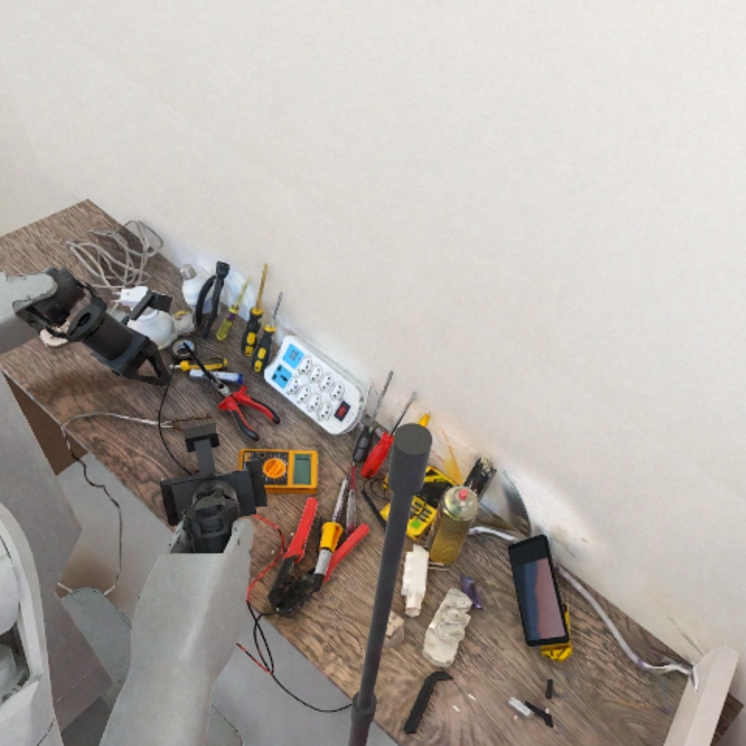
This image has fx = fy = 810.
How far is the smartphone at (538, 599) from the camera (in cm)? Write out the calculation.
Physical span: about 16.7 cm
Opposite edges: (525, 539), (549, 644)
Span in the image = sqrt((549 - 525)^2 + (644 - 539)^2) = 108 px
Depth = focal length * physical span / span in the image = 810 * 16.7 / 108 = 125.2 cm
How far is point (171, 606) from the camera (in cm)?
88.8
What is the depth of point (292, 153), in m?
1.11
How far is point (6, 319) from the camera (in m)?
1.07
